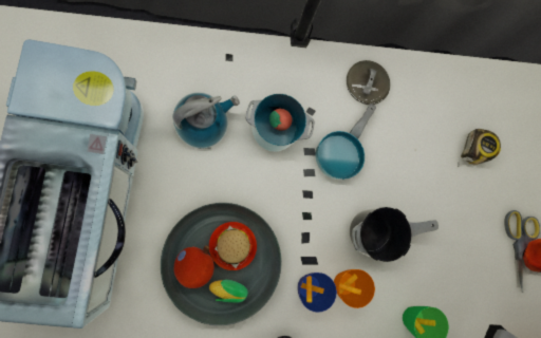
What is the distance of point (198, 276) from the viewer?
77.0 cm

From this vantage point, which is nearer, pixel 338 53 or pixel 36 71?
pixel 36 71

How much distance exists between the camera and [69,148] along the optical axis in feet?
2.128

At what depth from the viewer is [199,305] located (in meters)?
0.828

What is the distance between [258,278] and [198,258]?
153 mm

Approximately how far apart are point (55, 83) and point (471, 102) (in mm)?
937

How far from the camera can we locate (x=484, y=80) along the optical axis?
3.332 ft

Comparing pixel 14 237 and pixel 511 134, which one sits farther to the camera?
pixel 511 134

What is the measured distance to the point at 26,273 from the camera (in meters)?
0.630

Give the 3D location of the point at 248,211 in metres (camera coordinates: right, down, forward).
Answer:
(-0.047, 0.092, 0.847)

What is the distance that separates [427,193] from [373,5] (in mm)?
859

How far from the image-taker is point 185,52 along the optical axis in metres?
0.911

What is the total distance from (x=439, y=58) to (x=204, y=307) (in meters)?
0.829

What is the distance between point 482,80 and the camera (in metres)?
1.015

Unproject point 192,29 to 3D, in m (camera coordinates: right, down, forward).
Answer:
(-0.182, -0.328, 0.922)

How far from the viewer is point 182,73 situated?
90.3 cm
